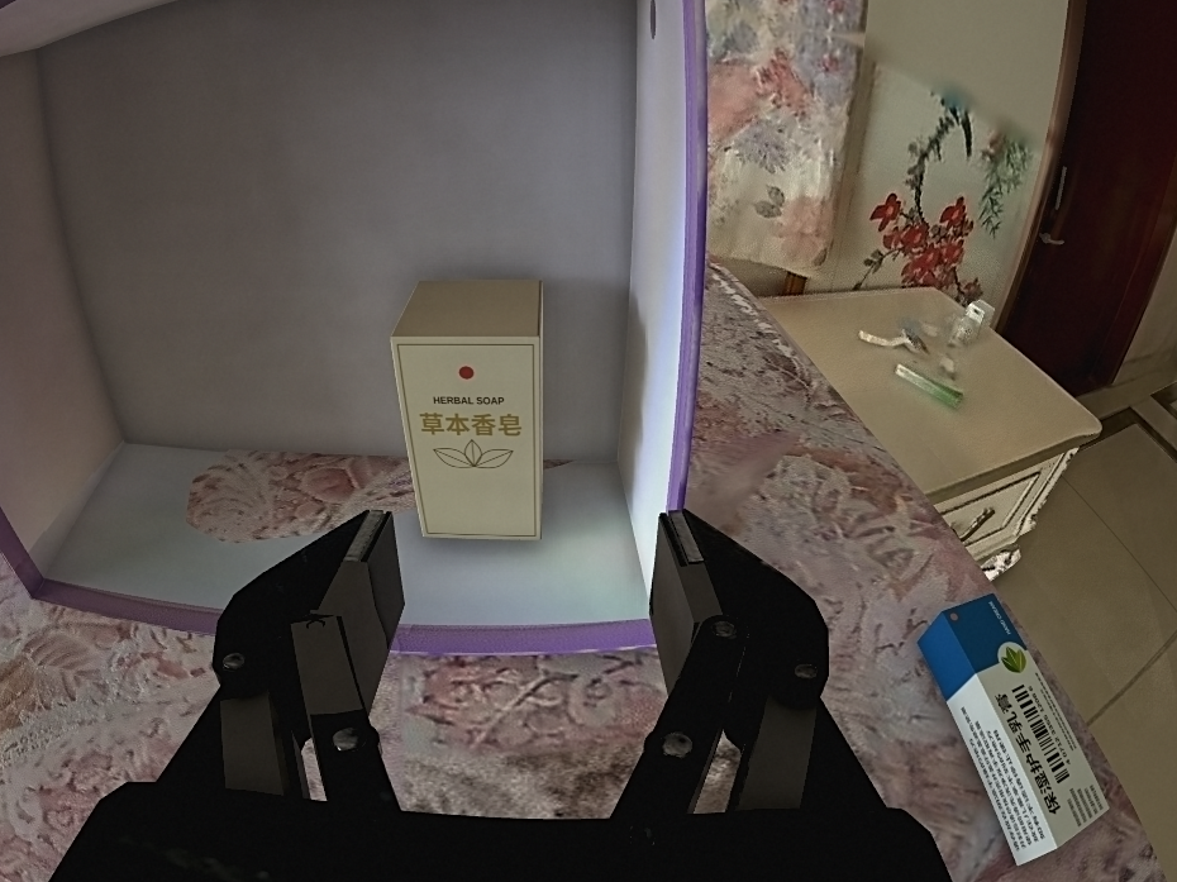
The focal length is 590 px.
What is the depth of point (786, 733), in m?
0.068
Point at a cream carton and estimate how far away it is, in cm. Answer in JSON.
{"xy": [460, 382], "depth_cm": 20.5}
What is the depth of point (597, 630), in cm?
20.9
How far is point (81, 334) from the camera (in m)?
0.258
